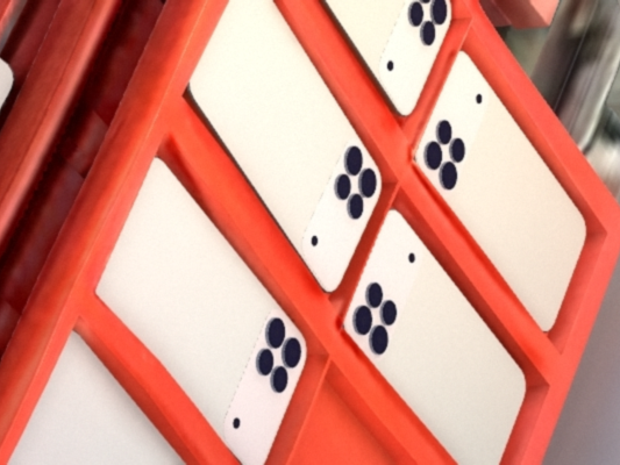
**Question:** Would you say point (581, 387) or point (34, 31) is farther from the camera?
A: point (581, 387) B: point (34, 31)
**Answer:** A: point (581, 387)

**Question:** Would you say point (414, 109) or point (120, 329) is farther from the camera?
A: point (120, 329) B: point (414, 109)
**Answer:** B: point (414, 109)

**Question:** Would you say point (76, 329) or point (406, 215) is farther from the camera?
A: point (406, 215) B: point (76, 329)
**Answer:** A: point (406, 215)

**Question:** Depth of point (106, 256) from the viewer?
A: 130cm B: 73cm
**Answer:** A: 130cm

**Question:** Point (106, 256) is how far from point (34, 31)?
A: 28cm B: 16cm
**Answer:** B: 16cm

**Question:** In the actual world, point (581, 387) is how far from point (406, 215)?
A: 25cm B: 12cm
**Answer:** A: 25cm

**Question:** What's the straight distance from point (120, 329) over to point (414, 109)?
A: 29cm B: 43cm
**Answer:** A: 29cm

